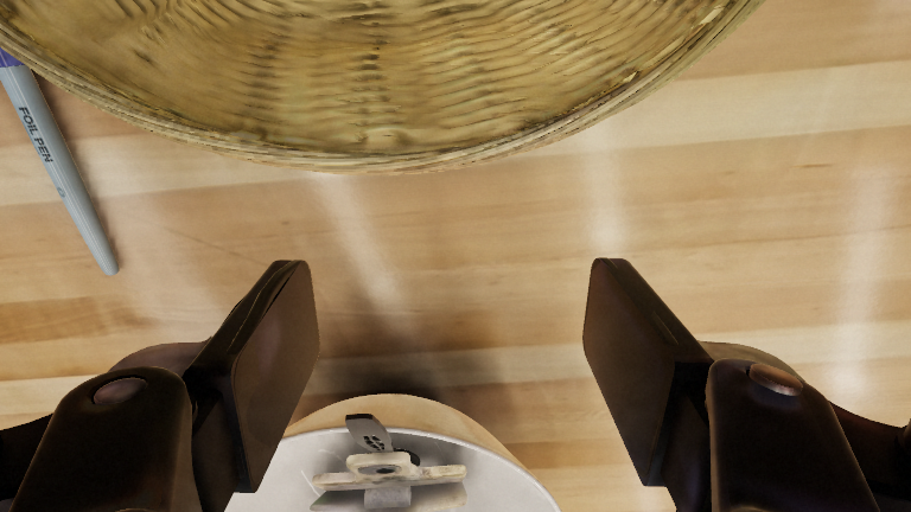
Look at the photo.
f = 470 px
Within 1.9 centimetres, is the end effector aimed at point <511, 108>?
A: Yes
B: No
-> B
Within 2.4 centimetres, is the end effector aimed at point <357, 145>?
A: No
B: Yes
-> A
Within 3.4 centimetres, is the end effector aimed at point <528, 254>?
A: No
B: Yes
-> A
camera to point <511, 108> distance pls
A: 27.8 centimetres
B: 14.2 centimetres
-> B
